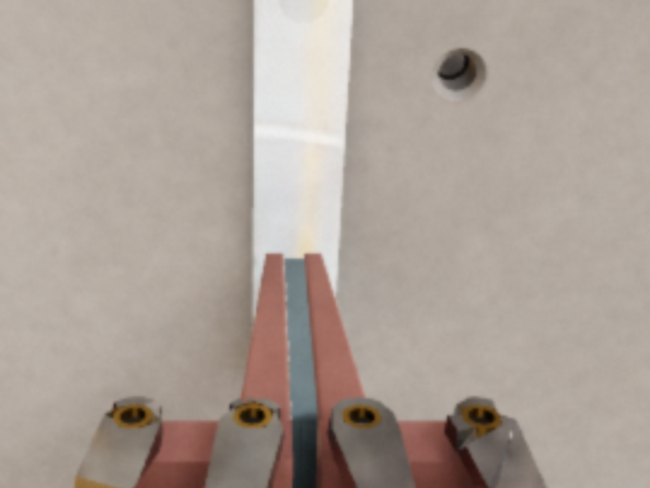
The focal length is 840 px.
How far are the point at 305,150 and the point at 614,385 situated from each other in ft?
0.38

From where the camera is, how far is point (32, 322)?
0.22 m

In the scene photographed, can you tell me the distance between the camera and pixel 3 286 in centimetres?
21.6

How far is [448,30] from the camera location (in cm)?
19.0

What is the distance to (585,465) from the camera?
0.848 feet

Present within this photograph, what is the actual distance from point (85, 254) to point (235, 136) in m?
0.05

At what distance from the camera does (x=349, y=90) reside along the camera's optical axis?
0.643 ft

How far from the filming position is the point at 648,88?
0.658 feet

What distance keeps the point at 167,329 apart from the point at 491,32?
113 mm

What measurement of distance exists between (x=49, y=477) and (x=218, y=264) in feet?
0.30

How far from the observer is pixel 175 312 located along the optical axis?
0.734 feet

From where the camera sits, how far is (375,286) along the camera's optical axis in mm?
223

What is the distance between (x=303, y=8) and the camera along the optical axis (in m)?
0.18

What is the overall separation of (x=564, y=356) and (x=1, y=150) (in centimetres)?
15.8

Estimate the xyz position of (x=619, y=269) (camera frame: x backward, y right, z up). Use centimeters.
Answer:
(-22.5, 7.6, -0.6)

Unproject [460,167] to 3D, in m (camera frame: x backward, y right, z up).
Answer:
(-0.208, 0.033, 0.019)

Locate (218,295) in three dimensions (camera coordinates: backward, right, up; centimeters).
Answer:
(-22.2, -2.8, -1.4)

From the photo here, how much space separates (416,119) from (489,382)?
0.08m
